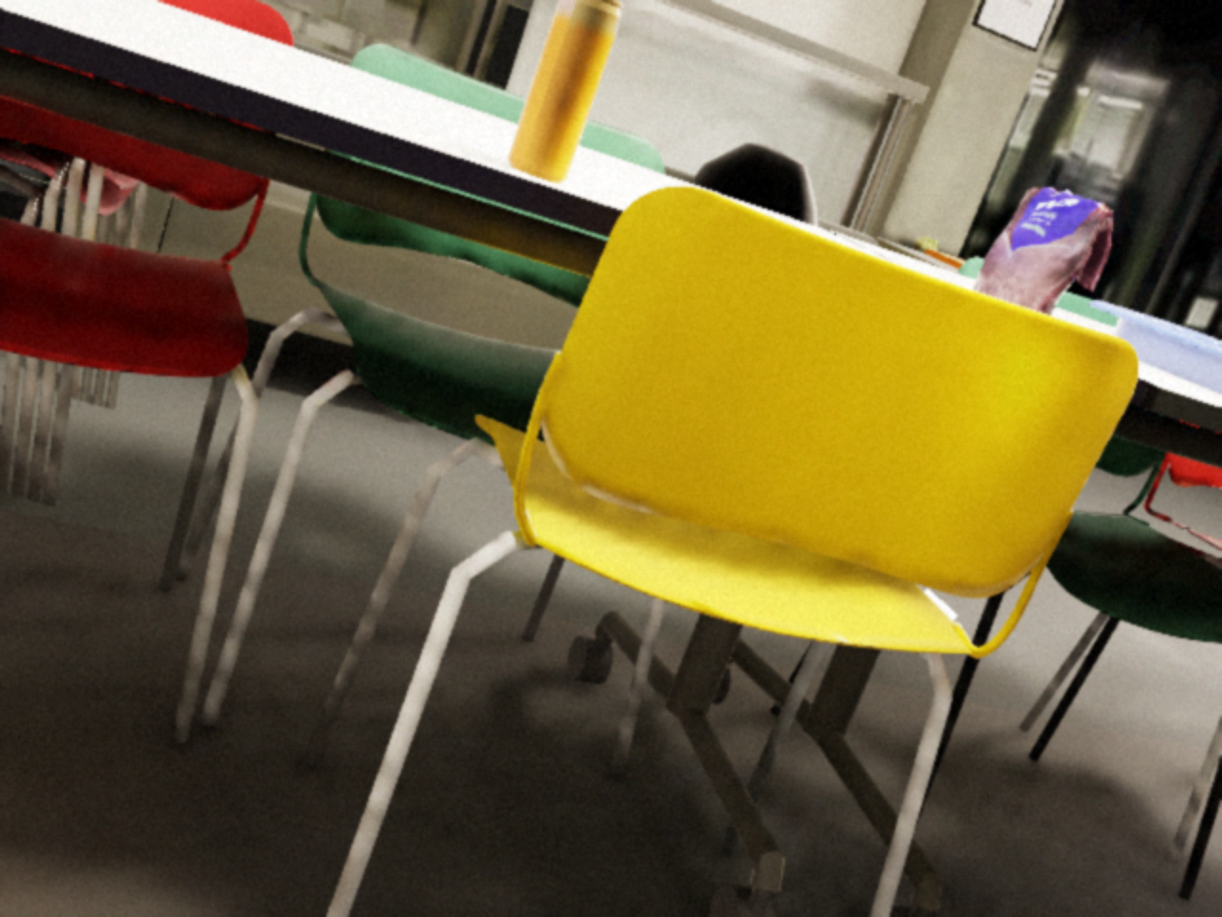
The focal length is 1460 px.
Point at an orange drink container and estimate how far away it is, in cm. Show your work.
Location: (581, 46)
Edge pixels: (534, 75), (595, 95)
Size in the image = √((595 − 534)² + (95 − 75)²) = 64 px
Real size ≈ 5.2 cm
Distance = focal length × real size ÷ size in the image = 1460 × 5.2 ÷ 64 = 118.6 cm
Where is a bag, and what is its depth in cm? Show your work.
Location: (1022, 258)
Edge pixels: (1000, 233), (1103, 269)
Size in the image = √((1103 − 1000)² + (269 − 233)²) = 109 px
Real size ≈ 11.1 cm
Distance = focal length × real size ÷ size in the image = 1460 × 11.1 ÷ 109 = 148.7 cm
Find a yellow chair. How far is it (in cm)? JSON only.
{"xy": [728, 486], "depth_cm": 116.2}
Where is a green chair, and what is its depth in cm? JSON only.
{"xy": [1116, 564], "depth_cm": 204.0}
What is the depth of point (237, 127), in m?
1.435
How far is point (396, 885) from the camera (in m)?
1.495
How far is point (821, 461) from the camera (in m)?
1.157
